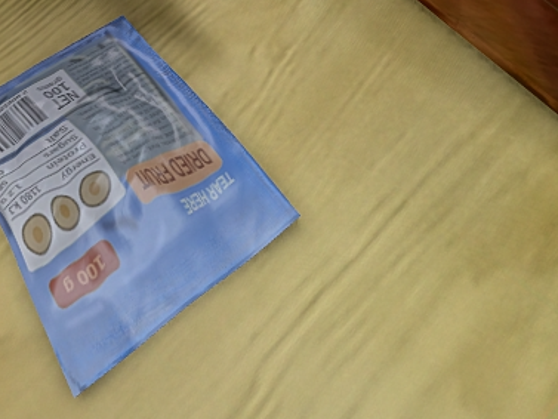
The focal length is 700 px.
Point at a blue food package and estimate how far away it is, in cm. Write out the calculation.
Position in the image: (150, 168)
Opposite edges: (14, 254), (205, 104)
Span in pixels = sqrt((205 - 14)^2 + (254 - 104)^2) = 243 px
True span ≈ 12.2 cm
Distance = focal length * true span / span in pixels = 700 * 12.2 / 243 = 35.1 cm
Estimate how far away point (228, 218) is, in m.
0.345
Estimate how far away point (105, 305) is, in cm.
33.1
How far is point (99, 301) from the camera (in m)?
0.332
